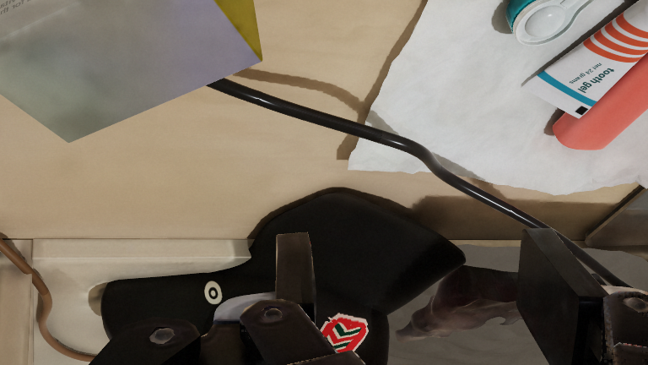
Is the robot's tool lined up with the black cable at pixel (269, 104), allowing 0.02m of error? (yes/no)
No
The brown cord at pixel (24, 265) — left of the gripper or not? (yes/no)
Yes
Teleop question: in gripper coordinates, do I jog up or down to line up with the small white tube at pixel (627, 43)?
Up
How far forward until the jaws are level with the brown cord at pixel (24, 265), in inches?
Approx. 9.5in
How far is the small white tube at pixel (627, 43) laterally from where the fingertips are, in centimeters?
Right by 13.9cm
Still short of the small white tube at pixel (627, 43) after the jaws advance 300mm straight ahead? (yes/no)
No
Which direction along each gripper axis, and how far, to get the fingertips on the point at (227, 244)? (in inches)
Left by 3.0in; down by 4.8in; forward by 11.5in
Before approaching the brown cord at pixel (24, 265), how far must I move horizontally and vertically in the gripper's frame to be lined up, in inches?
Left by 7.7in; down by 4.4in
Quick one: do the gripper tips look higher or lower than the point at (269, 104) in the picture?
Lower
